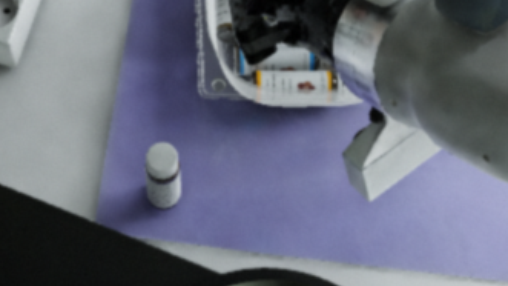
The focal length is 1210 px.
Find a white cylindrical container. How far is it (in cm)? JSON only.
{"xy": [164, 194], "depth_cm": 84.1}
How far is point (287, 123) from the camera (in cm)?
90.7
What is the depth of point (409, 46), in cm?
68.1
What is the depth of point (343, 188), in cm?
88.6
